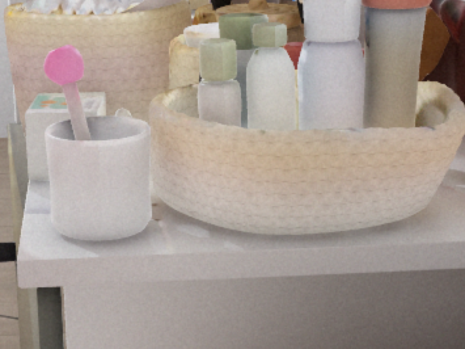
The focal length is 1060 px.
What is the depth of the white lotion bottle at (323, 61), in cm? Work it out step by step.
True size ≈ 4.2 cm
Opposite edges: (298, 61), (364, 61)
Size in the image = 364 - 298 = 66 px
Depth = focal length · true size / size in the image = 1060 · 4.2 / 66 = 67.5 cm
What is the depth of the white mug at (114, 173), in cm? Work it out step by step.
True size ≈ 6.4 cm
Opposite edges: (50, 179), (149, 171)
Size in the image = √((149 - 50)² + (179 - 171)²) = 99 px
Depth = focal length · true size / size in the image = 1060 · 6.4 / 99 = 68.5 cm
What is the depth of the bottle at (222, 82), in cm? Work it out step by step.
True size ≈ 2.5 cm
Opposite edges: (200, 82), (238, 82)
Size in the image = 238 - 200 = 38 px
Depth = focal length · true size / size in the image = 1060 · 2.5 / 38 = 69.7 cm
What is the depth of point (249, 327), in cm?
67.3
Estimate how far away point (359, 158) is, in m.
0.637
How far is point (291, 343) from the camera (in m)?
0.676
